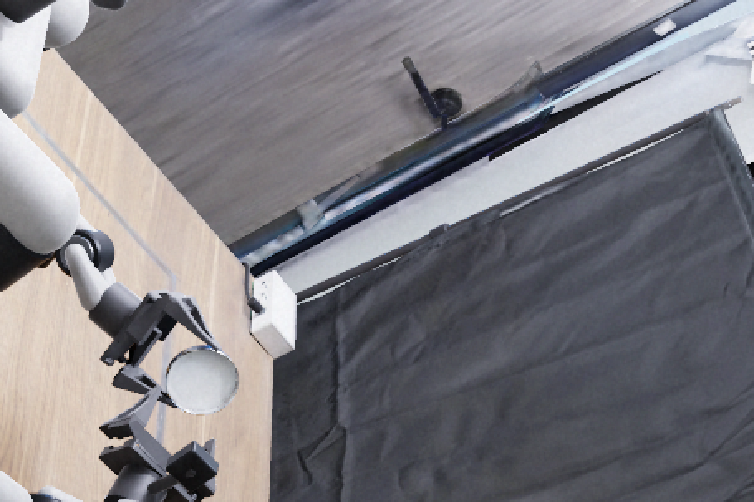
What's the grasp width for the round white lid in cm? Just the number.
8

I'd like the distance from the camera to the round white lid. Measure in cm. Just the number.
218

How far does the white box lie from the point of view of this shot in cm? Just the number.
310

